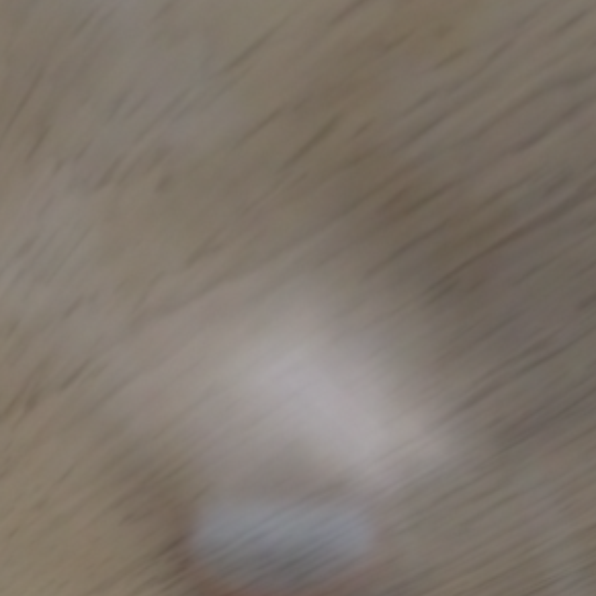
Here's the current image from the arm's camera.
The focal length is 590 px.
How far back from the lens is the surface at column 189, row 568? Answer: 12.7 centimetres
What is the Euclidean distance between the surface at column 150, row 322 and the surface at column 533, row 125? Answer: 6.7 centimetres
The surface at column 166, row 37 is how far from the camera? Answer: 7.4 centimetres
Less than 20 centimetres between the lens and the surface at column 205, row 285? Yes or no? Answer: Yes
